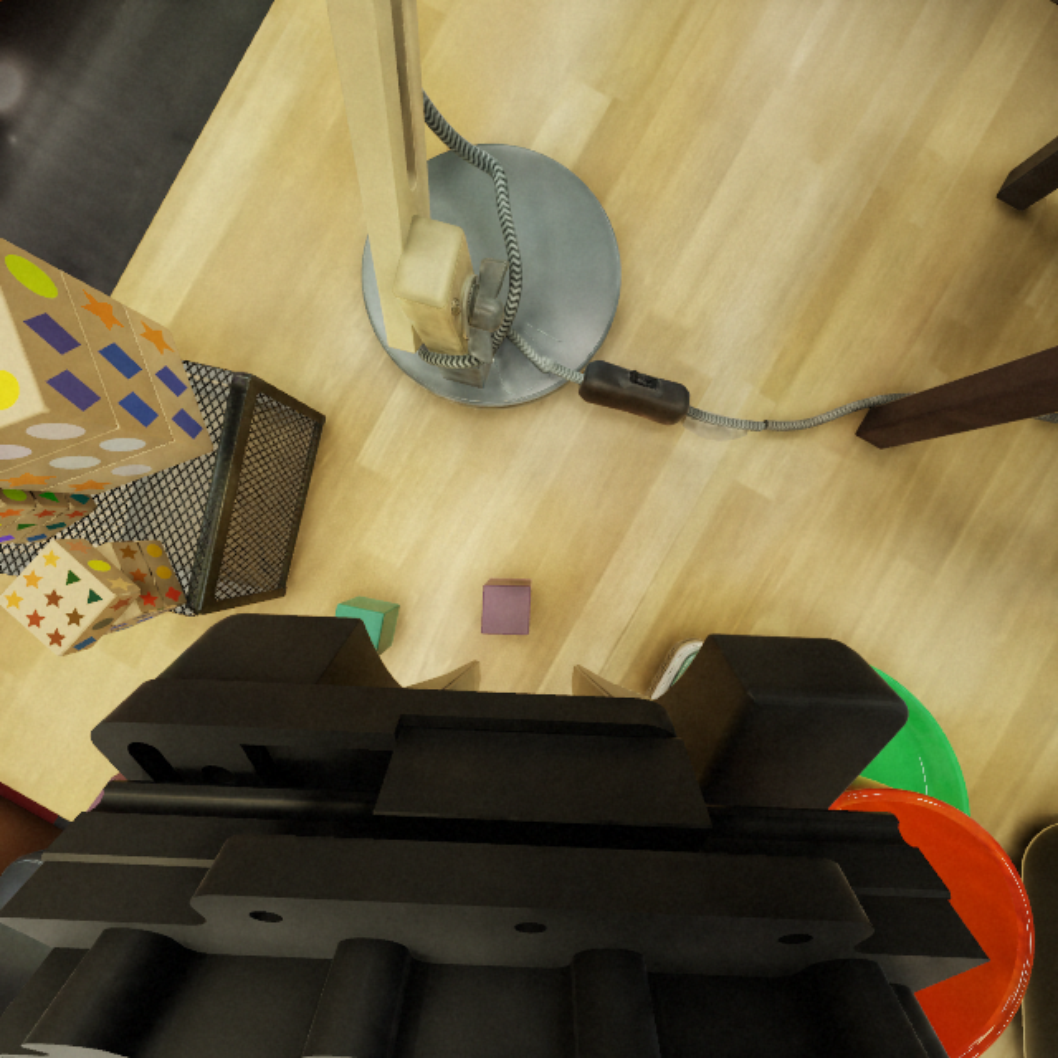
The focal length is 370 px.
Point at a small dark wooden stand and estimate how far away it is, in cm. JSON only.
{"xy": [1012, 379], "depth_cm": 14.7}
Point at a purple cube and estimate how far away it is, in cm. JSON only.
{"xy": [508, 619], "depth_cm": 19.3}
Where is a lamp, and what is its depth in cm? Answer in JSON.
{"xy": [519, 318], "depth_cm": 20.4}
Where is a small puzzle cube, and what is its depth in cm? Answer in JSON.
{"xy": [58, 514], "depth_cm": 14.8}
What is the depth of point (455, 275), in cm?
12.8
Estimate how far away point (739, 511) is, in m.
0.22
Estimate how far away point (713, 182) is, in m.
0.22
